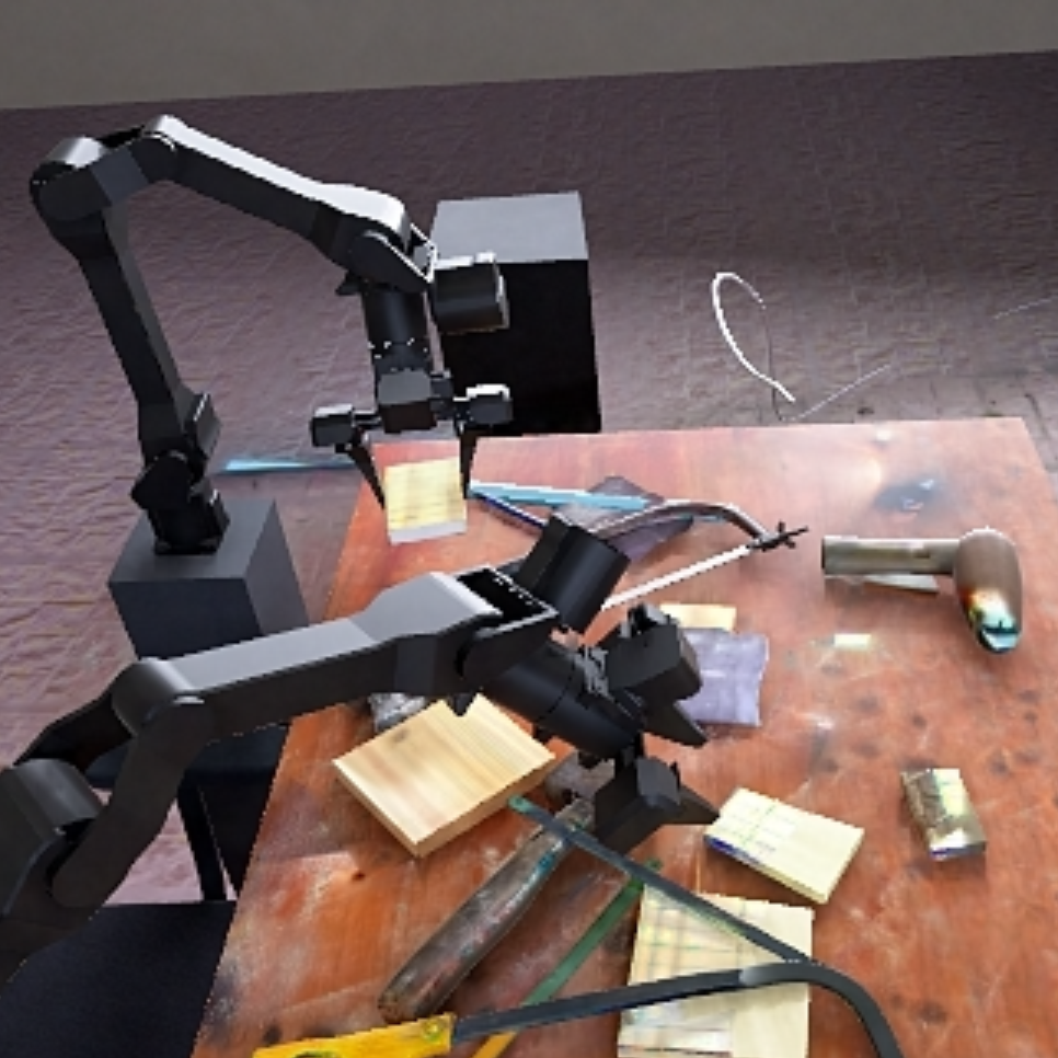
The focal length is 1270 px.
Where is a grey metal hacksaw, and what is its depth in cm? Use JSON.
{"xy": [770, 540], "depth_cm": 122.3}
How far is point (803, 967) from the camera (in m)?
0.86
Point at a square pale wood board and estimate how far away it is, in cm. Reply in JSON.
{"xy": [412, 790], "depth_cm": 100.4}
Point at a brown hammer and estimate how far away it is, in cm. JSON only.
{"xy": [399, 1000], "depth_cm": 83.4}
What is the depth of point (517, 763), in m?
1.02
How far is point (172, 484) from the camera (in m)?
1.23
